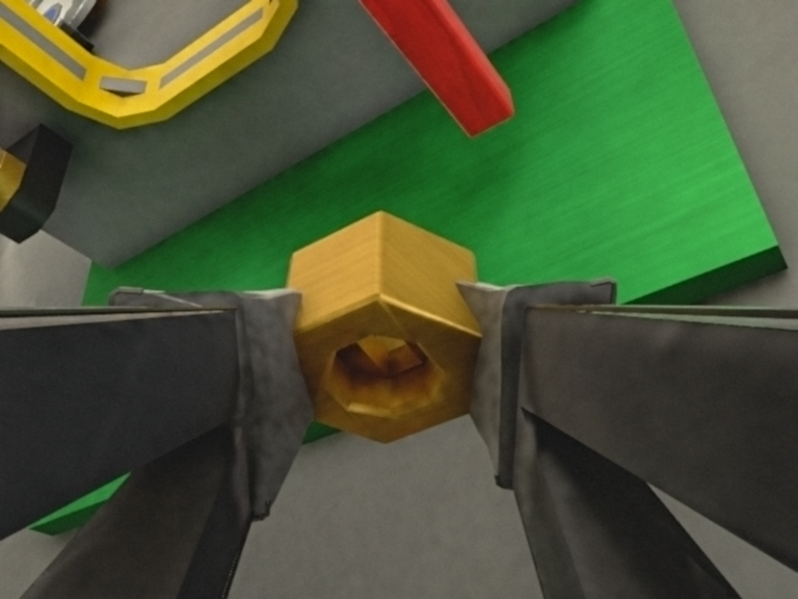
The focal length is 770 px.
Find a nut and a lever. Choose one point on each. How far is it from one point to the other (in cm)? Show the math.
Nut: pixel (414, 363), depth ~ 8.8 cm
Lever: pixel (462, 68), depth ~ 15.0 cm
Difference across the image ~ 5.4 cm
Depth difference = 15.0 - 8.8 = 6.2 cm
Total distance = sqrt(difference across the image**2 + depth difference**2) = sqrt(5.4**2 + 6.2**2) = 8.2 cm
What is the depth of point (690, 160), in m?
0.144
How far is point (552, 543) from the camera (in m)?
0.064
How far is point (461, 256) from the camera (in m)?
0.085
